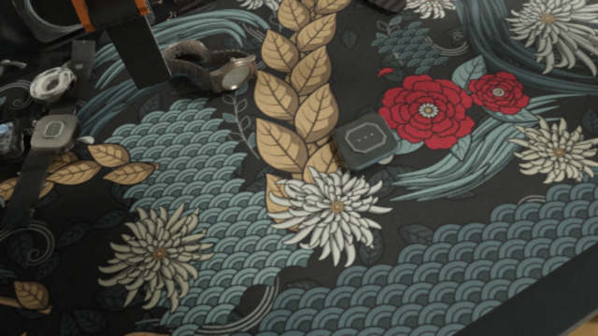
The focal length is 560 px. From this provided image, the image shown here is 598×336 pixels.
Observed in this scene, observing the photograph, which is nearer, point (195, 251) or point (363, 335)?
point (363, 335)

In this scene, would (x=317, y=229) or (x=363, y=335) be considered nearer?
(x=363, y=335)

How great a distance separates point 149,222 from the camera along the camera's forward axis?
36.2cm

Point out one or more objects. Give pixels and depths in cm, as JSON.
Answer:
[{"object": "dark grey square watch", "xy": [365, 147], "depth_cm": 37.8}, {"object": "small grey hardware", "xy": [21, 65], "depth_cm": 46.2}, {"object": "wristwatch", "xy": [234, 75], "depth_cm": 41.0}]

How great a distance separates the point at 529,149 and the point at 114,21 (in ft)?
0.897

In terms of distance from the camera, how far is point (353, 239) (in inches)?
13.54

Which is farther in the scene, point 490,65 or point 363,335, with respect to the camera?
point 490,65

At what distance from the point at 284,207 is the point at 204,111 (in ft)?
0.354

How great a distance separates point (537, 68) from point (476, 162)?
106mm

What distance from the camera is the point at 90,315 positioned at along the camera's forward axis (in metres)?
0.326

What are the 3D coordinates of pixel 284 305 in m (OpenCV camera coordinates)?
(-0.008, 0.080, 0.321)

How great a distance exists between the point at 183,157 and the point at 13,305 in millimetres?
141

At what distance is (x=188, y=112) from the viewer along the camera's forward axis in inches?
16.47

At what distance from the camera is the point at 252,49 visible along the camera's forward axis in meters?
0.455

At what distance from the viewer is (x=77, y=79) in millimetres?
444

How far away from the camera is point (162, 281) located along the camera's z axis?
336 mm

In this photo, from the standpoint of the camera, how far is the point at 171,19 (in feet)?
1.596

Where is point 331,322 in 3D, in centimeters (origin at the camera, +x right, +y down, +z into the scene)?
(1.8, 8.7, 31.4)
